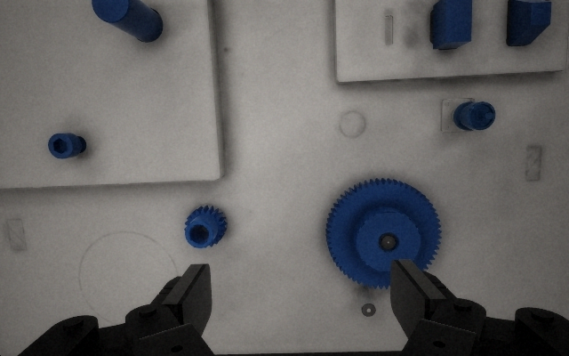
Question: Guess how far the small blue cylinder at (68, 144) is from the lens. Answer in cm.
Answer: 18.1

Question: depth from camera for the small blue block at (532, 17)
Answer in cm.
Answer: 16.7

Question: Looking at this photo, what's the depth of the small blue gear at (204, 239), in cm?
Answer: 20.1

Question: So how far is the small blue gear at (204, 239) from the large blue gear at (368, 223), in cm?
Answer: 8.9

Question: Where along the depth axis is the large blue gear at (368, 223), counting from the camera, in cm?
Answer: 19.0

